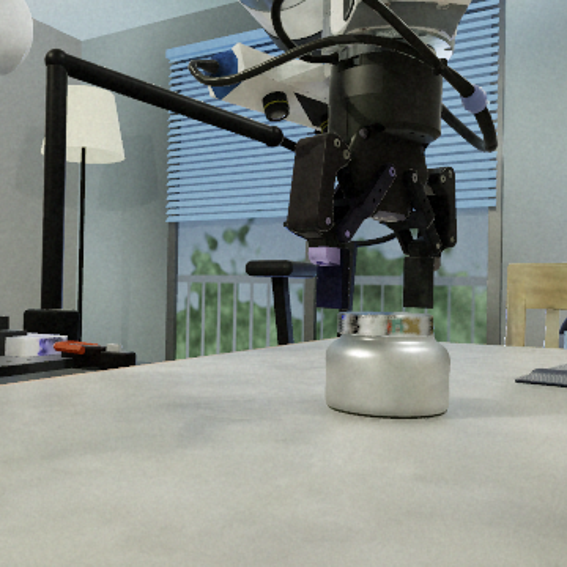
Question: Estimate the silver container at (x=413, y=388)'s real width, not how big it looks in the image. (in centimetres)
Answer: 5.0

Question: Calculate the distance from the silver container at (x=413, y=388) to the silver lid at (x=348, y=325). (in centimetres)
Answer: 5.7

Question: From the image, estimate how long the silver container at (x=413, y=388) really is. (in centimetres)
Answer: 7.7

